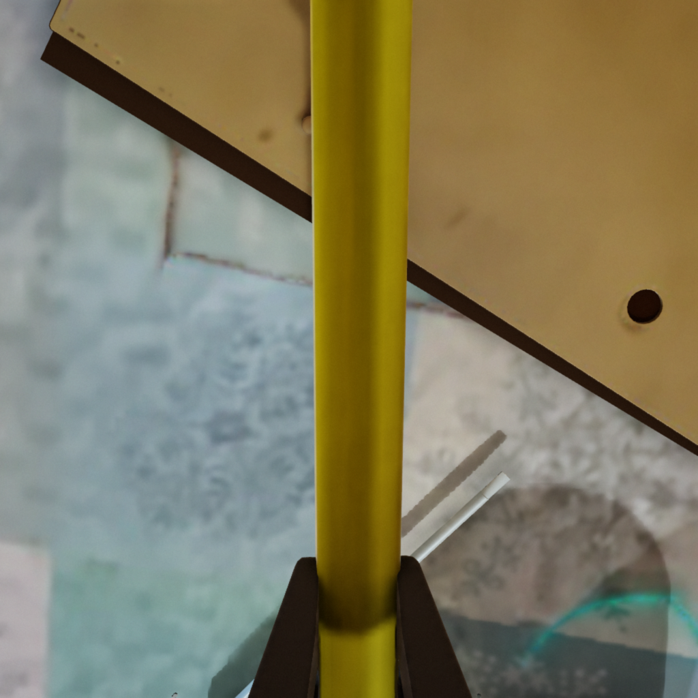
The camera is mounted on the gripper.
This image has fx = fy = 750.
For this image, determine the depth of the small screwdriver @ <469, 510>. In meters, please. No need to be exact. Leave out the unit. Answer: 0.21
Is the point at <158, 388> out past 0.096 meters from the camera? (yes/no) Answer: Yes.
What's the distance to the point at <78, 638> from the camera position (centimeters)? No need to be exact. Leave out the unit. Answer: 23
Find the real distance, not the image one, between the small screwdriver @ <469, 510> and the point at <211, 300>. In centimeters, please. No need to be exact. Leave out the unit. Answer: 9
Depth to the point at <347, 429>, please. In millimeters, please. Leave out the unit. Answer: 104
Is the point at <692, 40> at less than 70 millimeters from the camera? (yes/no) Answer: No.
